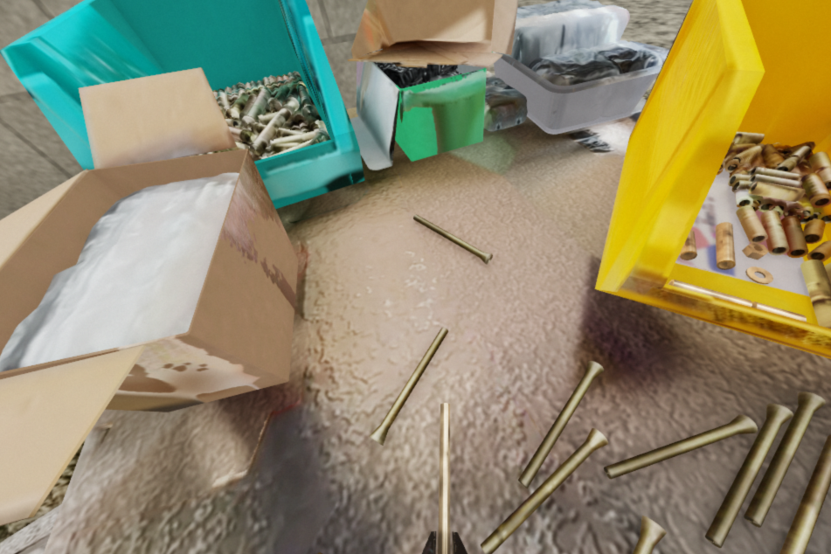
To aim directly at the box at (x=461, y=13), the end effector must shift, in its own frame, up.
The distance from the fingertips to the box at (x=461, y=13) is 417 millimeters.
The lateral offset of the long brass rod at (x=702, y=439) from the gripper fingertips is 116 millimeters to the right.
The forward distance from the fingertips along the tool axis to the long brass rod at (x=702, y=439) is 13 millimeters.
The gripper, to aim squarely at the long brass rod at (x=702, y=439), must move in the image up.
